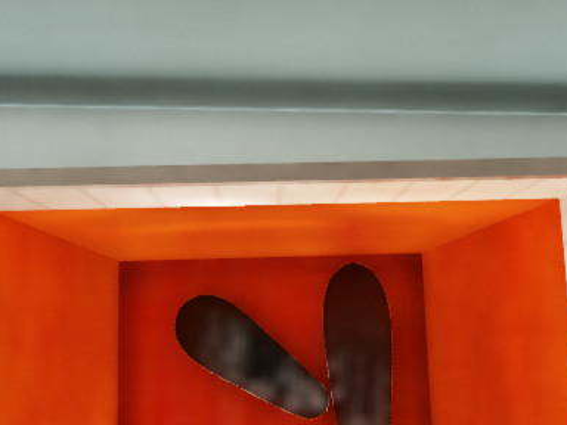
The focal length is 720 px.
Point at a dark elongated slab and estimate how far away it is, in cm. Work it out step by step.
Position in the image: (281, 382)
Edges: (180, 307), (323, 414)
Size in the image = √((323 - 180)² + (414 - 307)²) = 179 px
Physical size ≈ 3.8 cm
Depth = focal length · physical size / size in the image = 720 · 3.8 / 179 = 15.3 cm
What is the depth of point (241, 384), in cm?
15.3
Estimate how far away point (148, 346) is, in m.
0.16
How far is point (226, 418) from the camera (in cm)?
15.4
